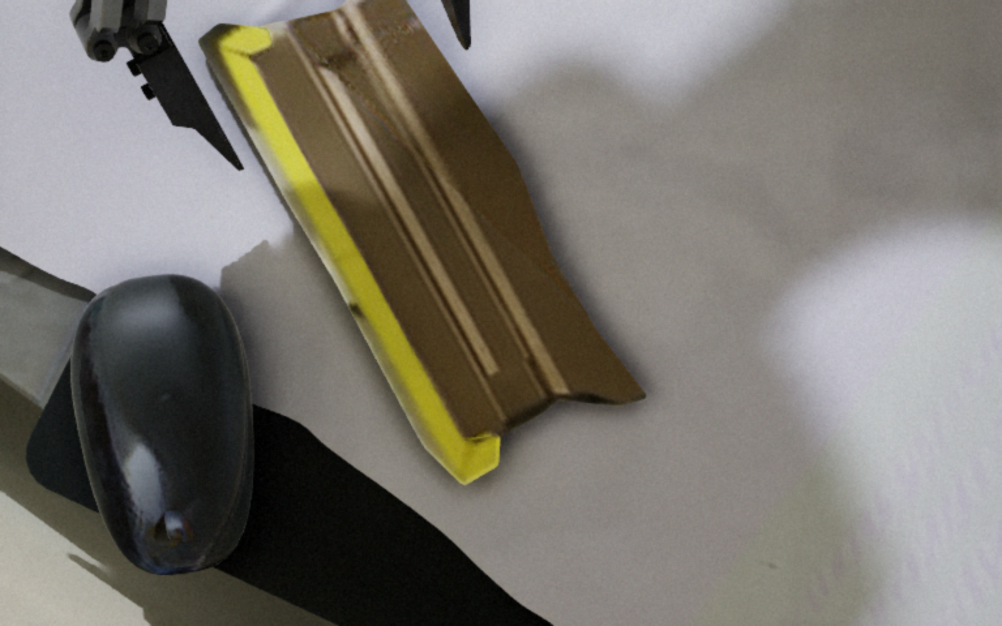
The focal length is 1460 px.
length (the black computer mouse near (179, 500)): 10.2 cm.
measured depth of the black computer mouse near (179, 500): 48.9 cm.
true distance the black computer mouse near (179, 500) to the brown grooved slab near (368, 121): 14.7 cm.
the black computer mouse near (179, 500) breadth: 5.8 cm.
